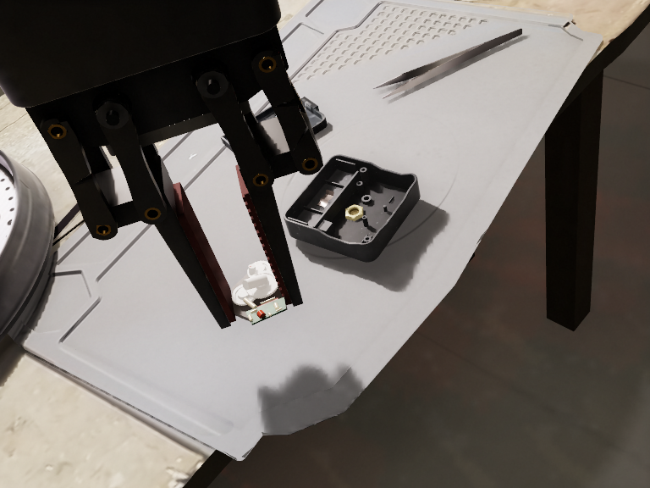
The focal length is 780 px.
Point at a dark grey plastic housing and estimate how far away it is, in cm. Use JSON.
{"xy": [356, 222], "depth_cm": 41.8}
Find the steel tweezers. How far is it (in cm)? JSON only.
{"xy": [432, 69], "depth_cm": 49.5}
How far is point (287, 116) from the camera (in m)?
0.276
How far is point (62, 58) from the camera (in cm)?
23.9
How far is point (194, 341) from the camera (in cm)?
39.2
